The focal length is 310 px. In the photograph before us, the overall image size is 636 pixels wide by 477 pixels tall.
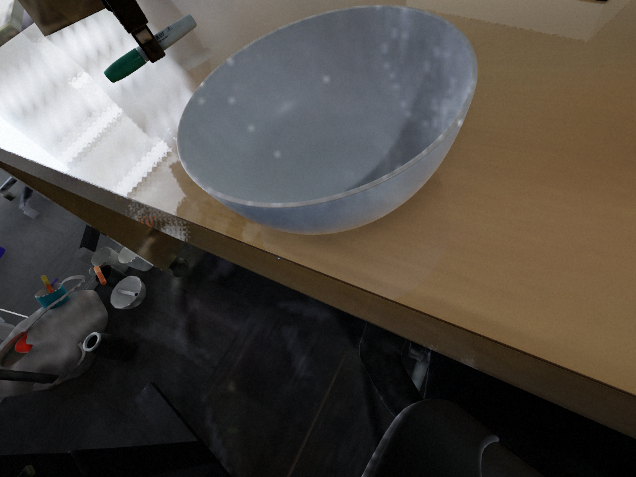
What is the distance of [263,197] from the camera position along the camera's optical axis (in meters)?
0.228

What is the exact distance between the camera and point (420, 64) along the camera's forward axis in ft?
0.689

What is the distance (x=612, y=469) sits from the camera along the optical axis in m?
0.350

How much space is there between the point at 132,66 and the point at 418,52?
0.386 m

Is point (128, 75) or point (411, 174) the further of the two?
point (128, 75)

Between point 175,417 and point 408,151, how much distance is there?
3.462 ft

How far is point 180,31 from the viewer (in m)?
0.414

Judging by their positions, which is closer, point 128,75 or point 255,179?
point 255,179

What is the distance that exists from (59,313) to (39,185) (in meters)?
0.608

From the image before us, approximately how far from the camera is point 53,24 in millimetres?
635

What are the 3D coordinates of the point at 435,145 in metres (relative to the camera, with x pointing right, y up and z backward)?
(0.051, 0.041, -0.134)

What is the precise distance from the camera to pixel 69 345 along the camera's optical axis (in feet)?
3.553

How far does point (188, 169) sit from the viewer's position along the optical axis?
0.554 feet

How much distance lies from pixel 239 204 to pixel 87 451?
710 millimetres

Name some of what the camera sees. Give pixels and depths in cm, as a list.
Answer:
- grey bowl (259, 136): 25.4 cm
- dark flask (103, 345): 103.0 cm
- green marker (171, 36): 41.2 cm

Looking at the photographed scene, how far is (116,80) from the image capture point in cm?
41.3

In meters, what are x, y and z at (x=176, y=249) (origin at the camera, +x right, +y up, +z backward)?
(-0.533, -0.043, -1.168)

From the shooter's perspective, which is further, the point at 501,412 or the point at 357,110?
the point at 501,412
